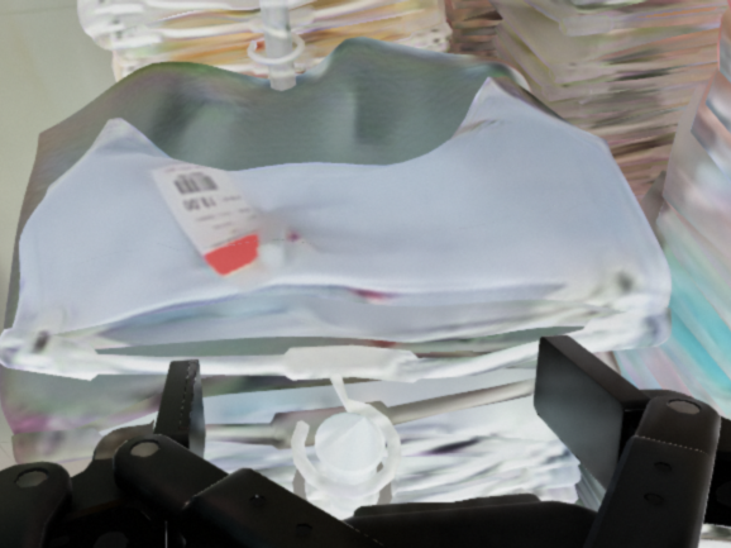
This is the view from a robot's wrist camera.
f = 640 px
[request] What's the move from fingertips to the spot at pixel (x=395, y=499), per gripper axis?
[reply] right: 5.9 cm; down: 17.2 cm; forward: 16.7 cm
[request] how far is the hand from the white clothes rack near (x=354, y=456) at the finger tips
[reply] 6.8 cm
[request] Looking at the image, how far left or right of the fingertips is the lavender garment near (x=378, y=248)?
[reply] right: 3.4 cm
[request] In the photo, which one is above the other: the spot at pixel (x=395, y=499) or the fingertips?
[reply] the fingertips
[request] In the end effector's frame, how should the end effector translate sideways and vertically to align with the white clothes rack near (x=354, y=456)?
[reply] right: 0.7 cm; down: 5.6 cm
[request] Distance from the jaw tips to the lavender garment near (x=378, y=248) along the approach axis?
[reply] 13.6 cm
